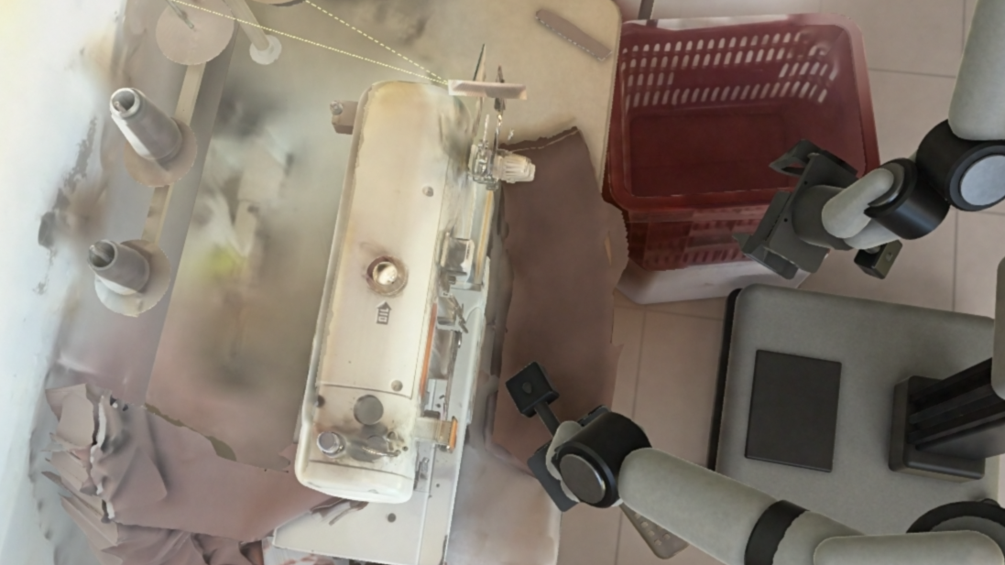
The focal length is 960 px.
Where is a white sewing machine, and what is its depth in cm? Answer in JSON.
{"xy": [365, 444], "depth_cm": 81.0}
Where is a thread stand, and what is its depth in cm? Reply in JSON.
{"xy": [189, 26], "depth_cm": 108.1}
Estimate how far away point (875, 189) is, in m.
0.818
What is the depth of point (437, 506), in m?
1.020
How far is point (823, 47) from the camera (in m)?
1.841
